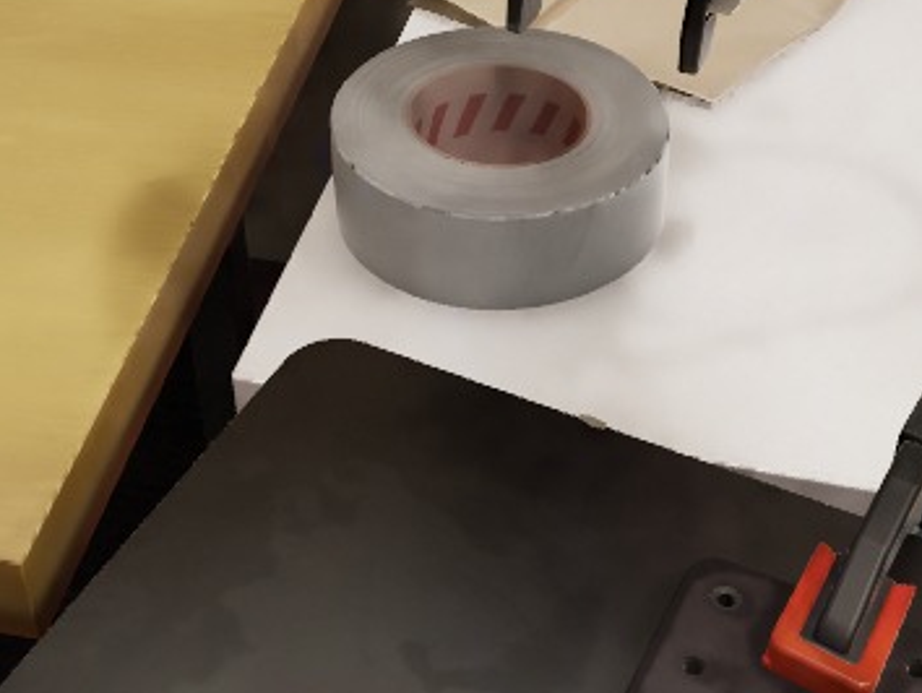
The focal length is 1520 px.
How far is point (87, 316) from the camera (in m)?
0.60
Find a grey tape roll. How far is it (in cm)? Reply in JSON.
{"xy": [446, 118], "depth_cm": 69.2}
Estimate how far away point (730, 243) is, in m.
0.67
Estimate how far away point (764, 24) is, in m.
0.78
